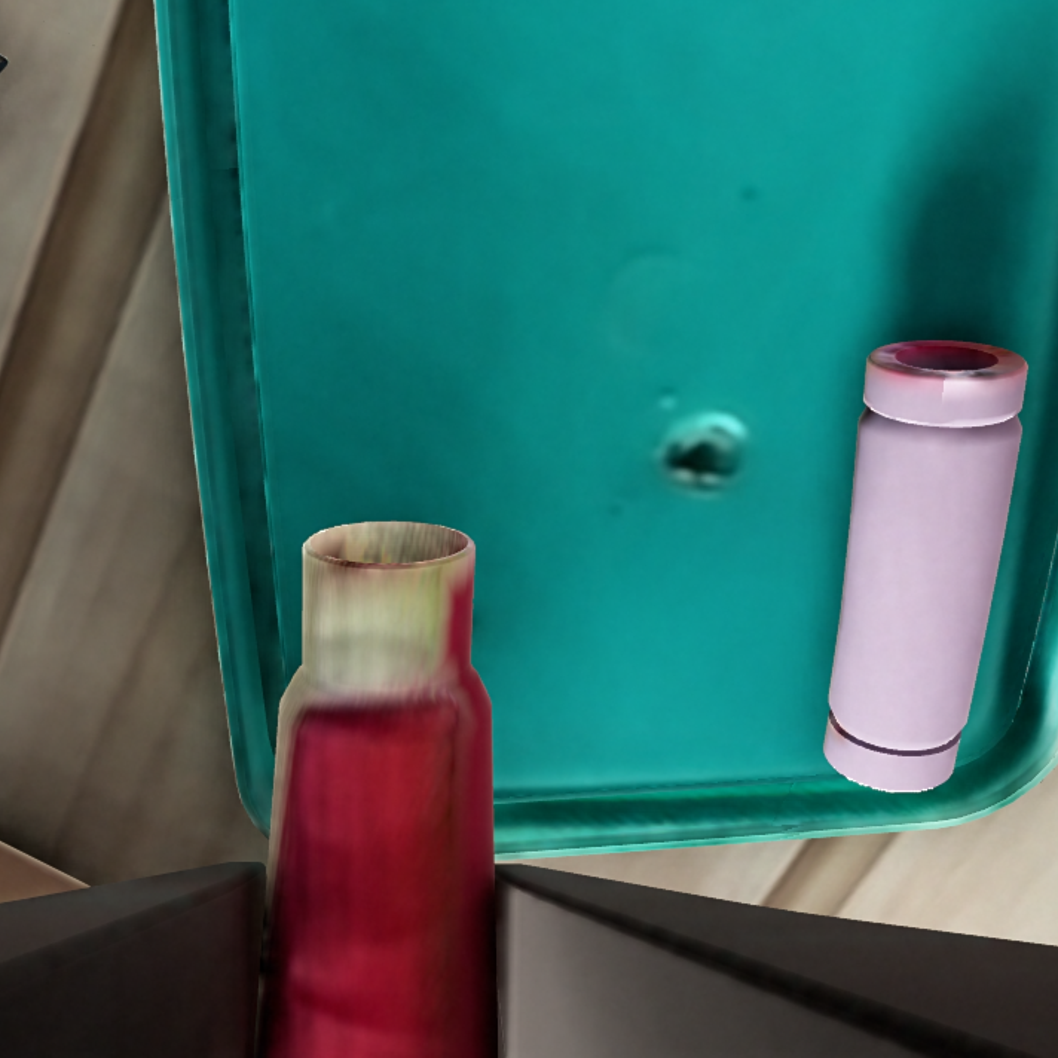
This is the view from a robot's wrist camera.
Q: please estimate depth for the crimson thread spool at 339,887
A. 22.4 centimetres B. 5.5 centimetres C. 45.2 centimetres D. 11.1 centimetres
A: B.
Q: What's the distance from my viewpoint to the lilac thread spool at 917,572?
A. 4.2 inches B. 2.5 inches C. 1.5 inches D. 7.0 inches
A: A.
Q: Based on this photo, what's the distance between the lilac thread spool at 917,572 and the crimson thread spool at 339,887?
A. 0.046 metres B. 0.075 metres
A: B.
